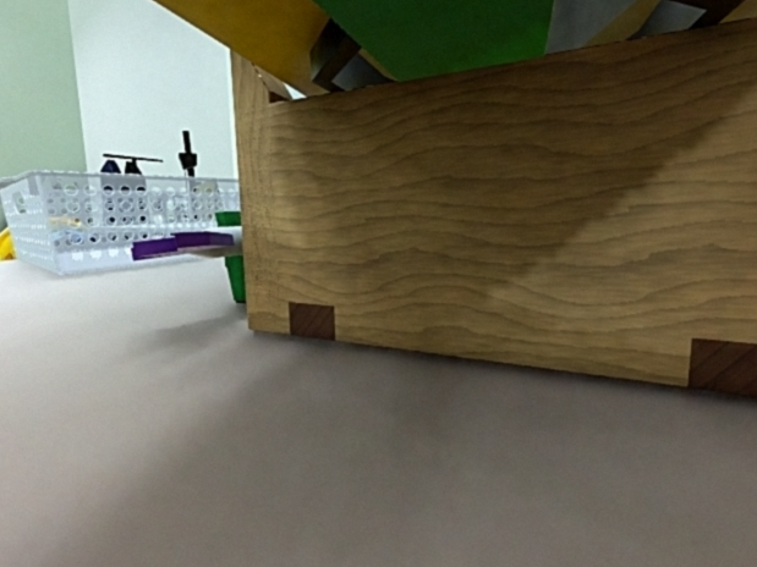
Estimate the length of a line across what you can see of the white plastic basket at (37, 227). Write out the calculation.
True size ≈ 7.6 cm
Opposite edges: (112, 269), (116, 173)
Apparent size = sqrt((116 - 112)^2 + (269 - 173)^2) = 96 px
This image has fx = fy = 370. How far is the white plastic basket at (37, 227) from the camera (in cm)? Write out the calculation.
Distance = focal length * true size / apparent size = 370 * 7.6 / 96 = 29.3 cm
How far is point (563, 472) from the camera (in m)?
0.06
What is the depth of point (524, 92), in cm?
9.0
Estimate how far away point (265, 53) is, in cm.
10.1
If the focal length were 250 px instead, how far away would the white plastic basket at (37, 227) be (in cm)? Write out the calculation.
Distance = focal length * true size / apparent size = 250 * 7.6 / 96 = 19.8 cm
